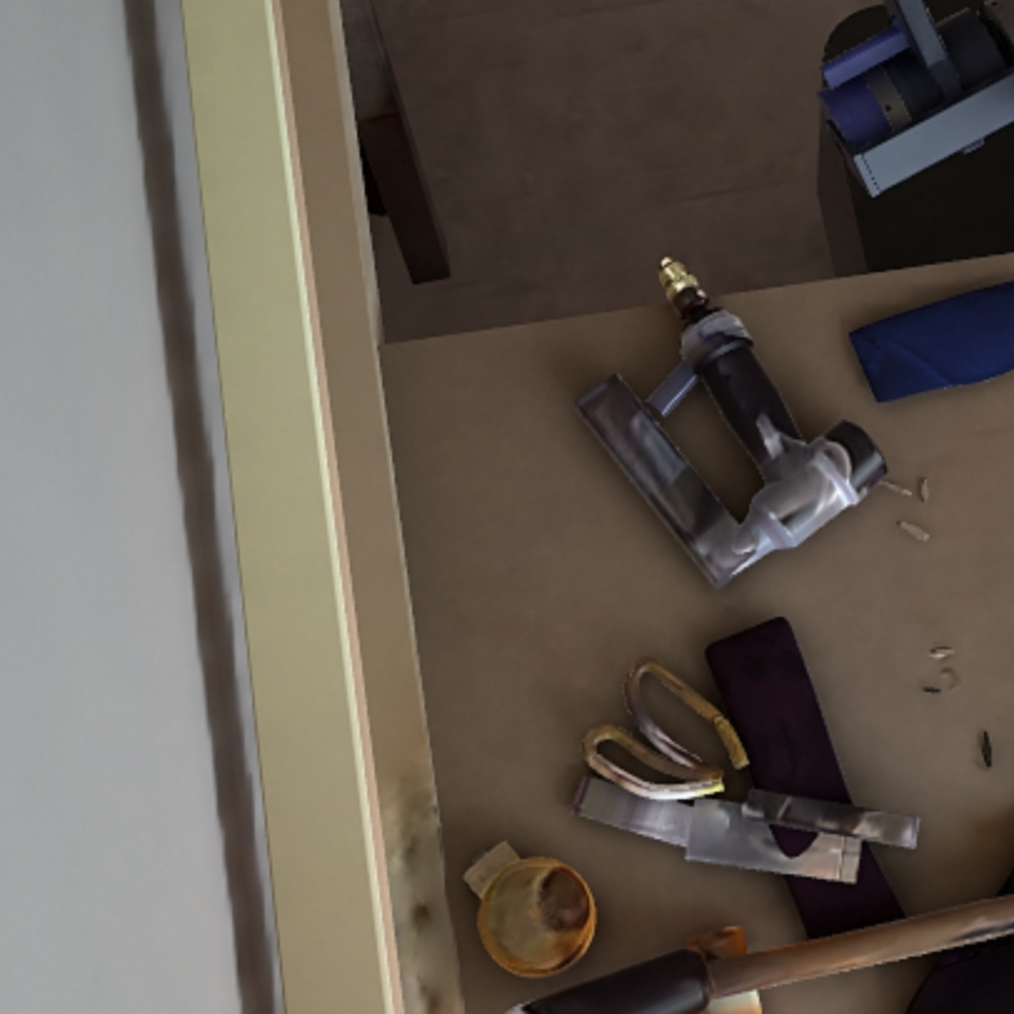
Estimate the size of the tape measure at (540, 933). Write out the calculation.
Real size ≈ 7.4 cm
Opposite edges: (521, 859), (552, 976)
Size in the image = sqrt((552 - 521)^2 + (976 - 859)^2) = 121 px
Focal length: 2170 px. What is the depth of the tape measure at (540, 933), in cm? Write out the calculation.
Depth = focal length * real size / size in the image = 2170 * 7.4 / 121 = 132.7 cm
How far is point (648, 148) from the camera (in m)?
2.721
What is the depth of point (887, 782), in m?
1.412
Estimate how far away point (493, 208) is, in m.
2.686
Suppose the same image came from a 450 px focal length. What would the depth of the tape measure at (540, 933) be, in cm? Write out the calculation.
Depth = focal length * real size / size in the image = 450 * 7.4 / 121 = 27.5 cm
